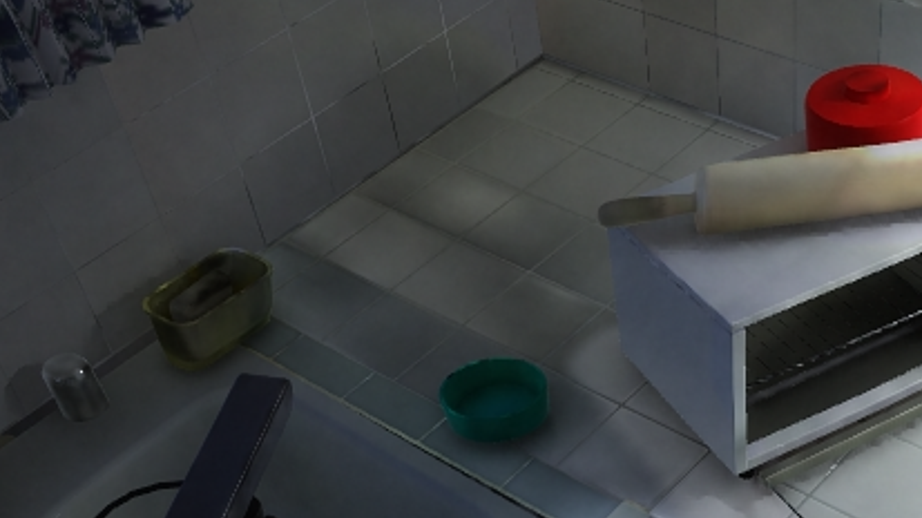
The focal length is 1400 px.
[request] I'm wondering whether the teal dish is less wide than 0.8 ft.
[reply] Yes.
[request] If you stretched a string from the sponge holder located at (215, 338) straight to the wooden rolling pin located at (865, 195), how long would it be? Use a full sentence.
[reply] Taking depth into account, the sponge holder located at (215, 338) and the wooden rolling pin located at (865, 195) are 2.3 ft apart.
[request] Who's farther from the camera here, the sponge holder or the wooden rolling pin? Use a full sentence.
[reply] For the sponge holder versus the wooden rolling pin, the deeper object is the sponge holder.
